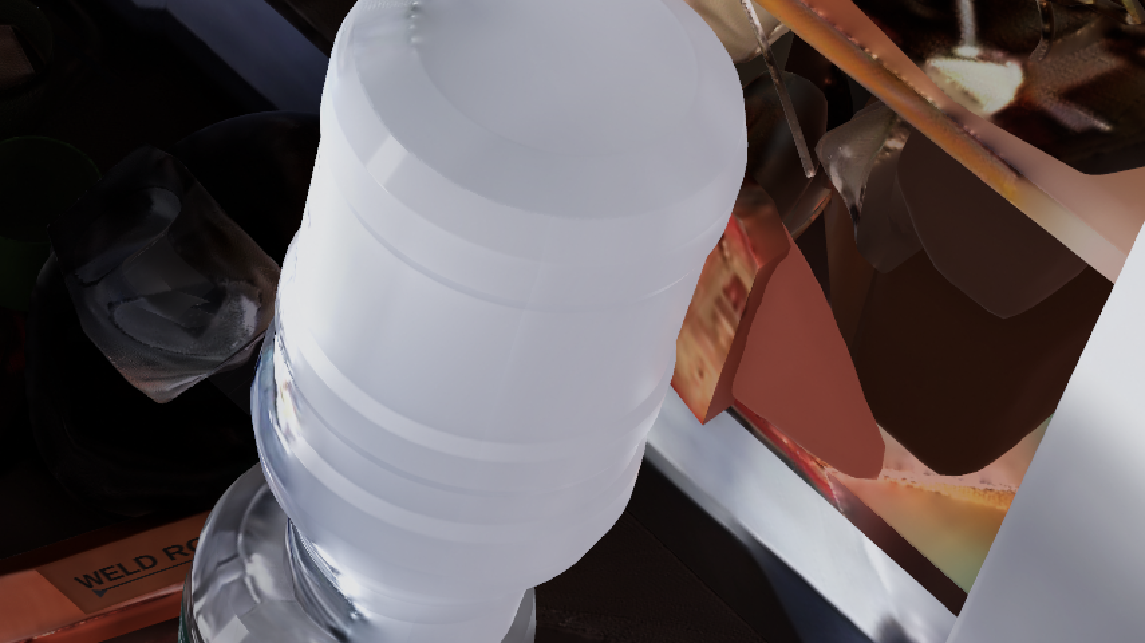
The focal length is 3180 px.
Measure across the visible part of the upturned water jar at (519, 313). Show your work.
Physical size ≈ 22.9 cm
Opposite edges: (285, 255), (675, 353)
Size in the image = √((675 − 285)² + (353 − 255)²) = 402 px
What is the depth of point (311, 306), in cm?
178.3
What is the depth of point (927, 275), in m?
2.02
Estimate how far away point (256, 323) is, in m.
2.15
